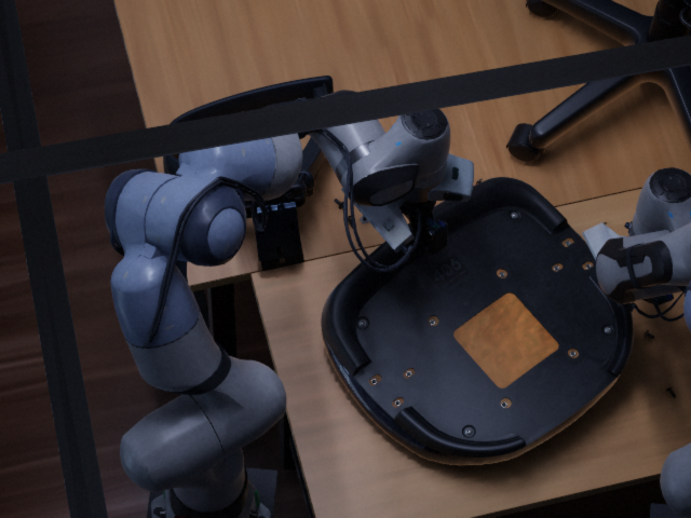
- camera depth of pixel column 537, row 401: 3.60 m
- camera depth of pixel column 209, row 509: 3.42 m
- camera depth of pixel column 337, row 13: 4.02 m
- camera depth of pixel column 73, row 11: 4.90 m
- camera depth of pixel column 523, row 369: 3.62 m
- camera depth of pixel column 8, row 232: 4.65 m
